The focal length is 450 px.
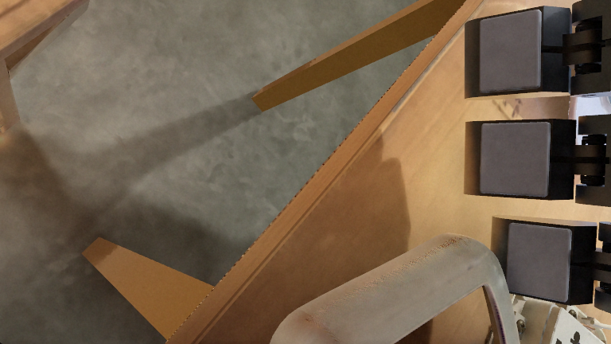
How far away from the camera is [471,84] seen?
6.60 inches

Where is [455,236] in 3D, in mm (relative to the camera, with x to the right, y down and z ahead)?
(56, 24, 167)

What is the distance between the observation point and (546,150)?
155 millimetres

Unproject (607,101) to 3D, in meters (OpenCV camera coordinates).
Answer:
(0.172, -0.040, 0.256)

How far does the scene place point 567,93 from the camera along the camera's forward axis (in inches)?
6.26

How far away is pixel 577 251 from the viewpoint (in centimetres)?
16.1

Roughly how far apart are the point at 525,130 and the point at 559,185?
0.075ft

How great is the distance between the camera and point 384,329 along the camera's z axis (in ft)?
0.442

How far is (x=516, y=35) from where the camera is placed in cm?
15.4

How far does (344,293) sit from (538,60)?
0.330 feet

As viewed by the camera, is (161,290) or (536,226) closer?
(536,226)

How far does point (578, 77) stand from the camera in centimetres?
15.1

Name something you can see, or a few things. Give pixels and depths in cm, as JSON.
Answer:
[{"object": "white outlet cover plate", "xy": [433, 263], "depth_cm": 15.2}]

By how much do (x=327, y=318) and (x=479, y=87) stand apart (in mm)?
98

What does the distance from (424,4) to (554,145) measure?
0.420 metres

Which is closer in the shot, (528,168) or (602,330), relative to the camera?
(528,168)

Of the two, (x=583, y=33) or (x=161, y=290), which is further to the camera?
(x=161, y=290)

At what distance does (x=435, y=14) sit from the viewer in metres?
0.525
